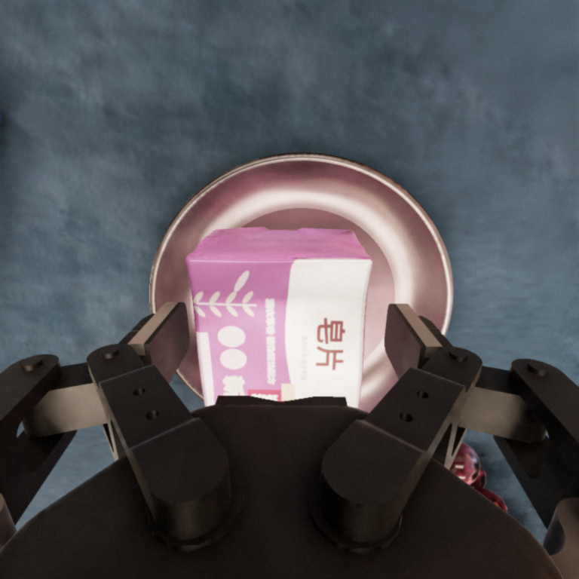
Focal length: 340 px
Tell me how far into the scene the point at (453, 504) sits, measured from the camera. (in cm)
Approximately 6 cm
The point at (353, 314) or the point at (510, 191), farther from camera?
The point at (510, 191)
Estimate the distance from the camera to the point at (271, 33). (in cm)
Approximately 13 cm
